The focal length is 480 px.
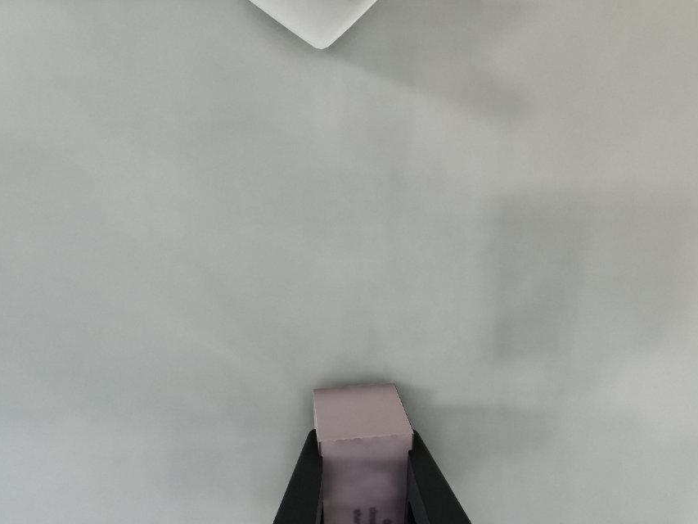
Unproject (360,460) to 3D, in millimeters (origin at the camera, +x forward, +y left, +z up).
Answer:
(104, -2, -43)

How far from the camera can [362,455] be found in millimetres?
103

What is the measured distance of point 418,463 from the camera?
100mm

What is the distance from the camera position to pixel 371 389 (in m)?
0.119

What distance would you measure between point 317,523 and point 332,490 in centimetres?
1.8

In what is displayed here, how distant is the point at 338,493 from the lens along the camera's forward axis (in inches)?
4.17

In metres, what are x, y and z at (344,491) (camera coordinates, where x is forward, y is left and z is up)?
(0.106, 0.001, -0.051)

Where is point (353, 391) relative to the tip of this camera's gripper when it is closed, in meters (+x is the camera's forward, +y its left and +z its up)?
(0.000, 0.002, 0.013)

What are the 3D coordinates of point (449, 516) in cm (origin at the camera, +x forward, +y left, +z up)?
(8.5, -1.8, -4.5)

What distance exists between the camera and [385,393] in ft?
0.385

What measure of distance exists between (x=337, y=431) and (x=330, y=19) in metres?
0.082

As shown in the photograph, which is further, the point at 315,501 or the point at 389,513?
the point at 389,513

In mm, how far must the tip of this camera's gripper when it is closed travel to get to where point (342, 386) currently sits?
14

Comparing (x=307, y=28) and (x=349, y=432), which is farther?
(x=349, y=432)

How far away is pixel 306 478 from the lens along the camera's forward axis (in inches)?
3.73

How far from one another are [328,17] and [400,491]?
97 mm

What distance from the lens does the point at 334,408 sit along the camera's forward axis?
112mm

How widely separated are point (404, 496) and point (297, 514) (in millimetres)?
33

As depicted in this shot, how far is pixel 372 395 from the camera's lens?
0.383 ft

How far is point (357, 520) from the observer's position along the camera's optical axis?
0.357 ft

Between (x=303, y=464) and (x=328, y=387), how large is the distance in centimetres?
2.4

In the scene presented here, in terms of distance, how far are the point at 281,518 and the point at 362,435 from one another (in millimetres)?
25
